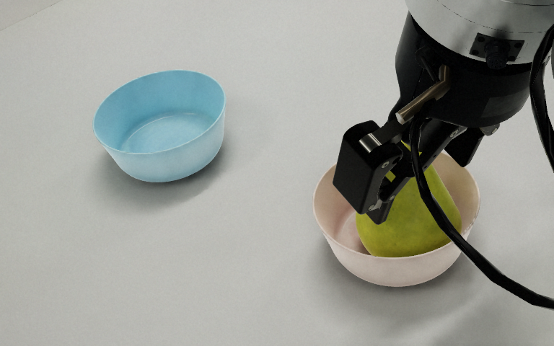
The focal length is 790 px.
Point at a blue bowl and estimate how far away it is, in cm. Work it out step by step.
Position in the image: (180, 133)
Edges: (92, 125), (224, 125)
Size in the image = 224 − 92 = 132 px
Physical size ≈ 11.7 cm
Distance from the camera = focal length × physical size ÷ size in the image = 790 × 11.7 ÷ 132 = 70.0 cm
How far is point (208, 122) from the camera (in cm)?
73.2
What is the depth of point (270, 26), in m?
0.851
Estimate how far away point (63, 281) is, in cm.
61.4
